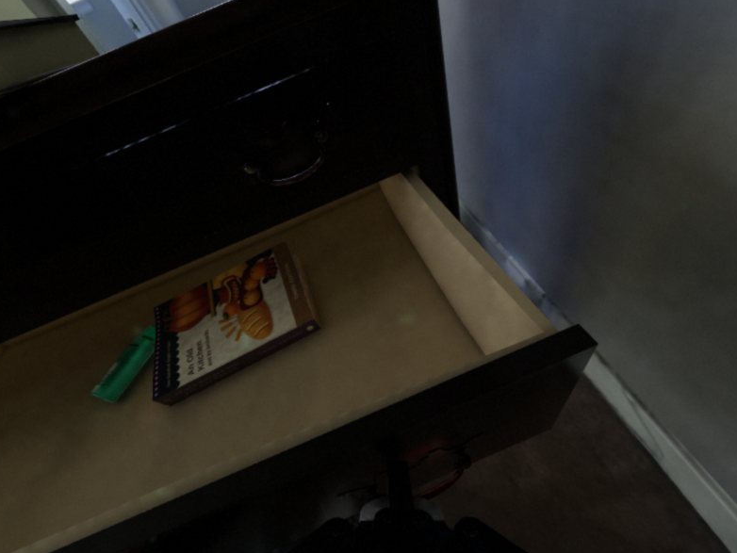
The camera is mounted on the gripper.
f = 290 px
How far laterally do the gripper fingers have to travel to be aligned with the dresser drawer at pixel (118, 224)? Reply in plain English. Roughly 223 millimetres to the left for the dresser drawer at pixel (118, 224).
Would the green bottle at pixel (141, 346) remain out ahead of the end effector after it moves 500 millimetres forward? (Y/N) N
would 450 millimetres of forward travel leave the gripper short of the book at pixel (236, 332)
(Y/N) N
